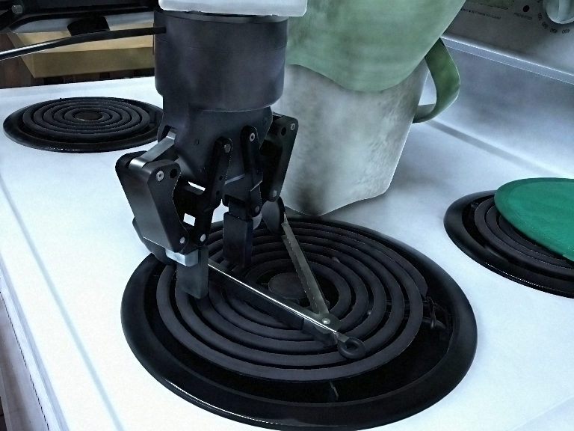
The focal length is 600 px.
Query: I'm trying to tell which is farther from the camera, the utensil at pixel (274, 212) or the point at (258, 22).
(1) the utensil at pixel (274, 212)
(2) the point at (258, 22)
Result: 1
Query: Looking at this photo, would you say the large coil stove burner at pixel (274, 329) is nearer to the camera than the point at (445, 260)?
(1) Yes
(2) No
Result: 1
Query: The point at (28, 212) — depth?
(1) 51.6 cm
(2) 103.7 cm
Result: 1
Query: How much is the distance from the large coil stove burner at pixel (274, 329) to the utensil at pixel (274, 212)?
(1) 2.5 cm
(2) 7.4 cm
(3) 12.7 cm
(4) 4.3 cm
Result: 3
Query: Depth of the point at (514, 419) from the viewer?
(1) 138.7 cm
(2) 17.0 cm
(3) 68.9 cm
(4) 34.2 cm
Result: 4
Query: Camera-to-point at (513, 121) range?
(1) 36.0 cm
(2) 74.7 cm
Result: 2
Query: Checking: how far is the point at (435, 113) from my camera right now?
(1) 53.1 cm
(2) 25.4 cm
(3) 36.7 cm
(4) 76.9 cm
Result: 1
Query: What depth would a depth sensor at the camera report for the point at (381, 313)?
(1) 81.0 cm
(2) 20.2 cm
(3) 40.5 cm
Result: 3
